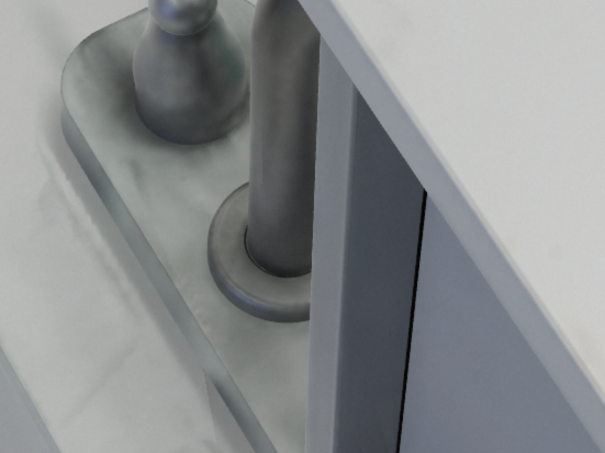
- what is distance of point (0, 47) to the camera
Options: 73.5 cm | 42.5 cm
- 73.5 cm
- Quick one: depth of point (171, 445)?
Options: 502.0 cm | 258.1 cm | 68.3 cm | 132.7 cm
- 68.3 cm
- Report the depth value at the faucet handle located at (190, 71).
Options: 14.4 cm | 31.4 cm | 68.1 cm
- 68.1 cm
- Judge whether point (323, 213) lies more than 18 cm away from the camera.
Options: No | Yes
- Yes
